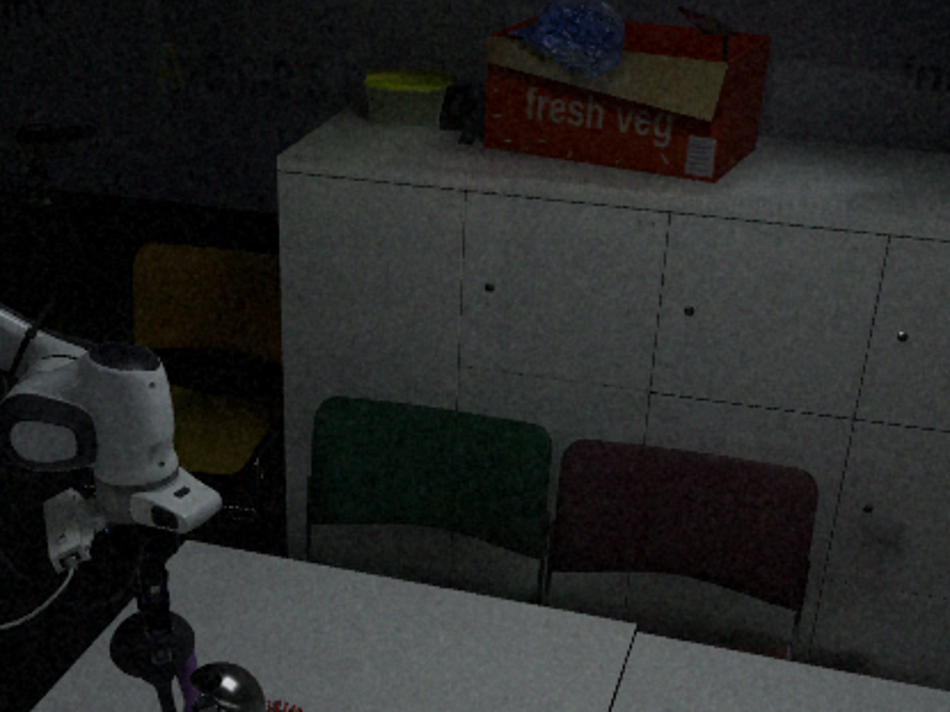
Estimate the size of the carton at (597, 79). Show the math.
True span ≈ 55.8 cm
Edge pixels: (488, 62), (761, 105)
Apparent span = √((761 - 488)² + (105 - 62)²) = 276 px
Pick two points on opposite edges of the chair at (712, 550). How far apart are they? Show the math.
True span ≈ 47.8 cm
Edge pixels: (549, 524), (810, 567)
Apparent span = √((810 - 549)² + (567 - 524)²) = 265 px
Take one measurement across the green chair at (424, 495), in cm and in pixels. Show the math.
True span ≈ 49.0 cm
Edge pixels: (307, 476), (551, 517)
Apparent span = √((551 - 307)² + (517 - 476)²) = 247 px
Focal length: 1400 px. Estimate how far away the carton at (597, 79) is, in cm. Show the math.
Depth = focal length × true span / apparent span = 1400 × 55.8 / 276 = 283.0 cm
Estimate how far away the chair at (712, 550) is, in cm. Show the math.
Depth = focal length × true span / apparent span = 1400 × 47.8 / 265 = 252.5 cm
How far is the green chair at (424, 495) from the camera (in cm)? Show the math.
Depth = focal length × true span / apparent span = 1400 × 49.0 / 247 = 277.7 cm
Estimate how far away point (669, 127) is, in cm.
269.2
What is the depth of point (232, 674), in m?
1.466
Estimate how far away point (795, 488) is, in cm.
250.2
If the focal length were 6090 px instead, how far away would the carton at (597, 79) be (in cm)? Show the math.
Depth = focal length × true span / apparent span = 6090 × 55.8 / 276 = 1231.2 cm
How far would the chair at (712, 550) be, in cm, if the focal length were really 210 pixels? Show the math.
Depth = focal length × true span / apparent span = 210 × 47.8 / 265 = 37.9 cm
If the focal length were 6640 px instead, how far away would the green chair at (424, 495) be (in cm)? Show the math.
Depth = focal length × true span / apparent span = 6640 × 49.0 / 247 = 1317.2 cm
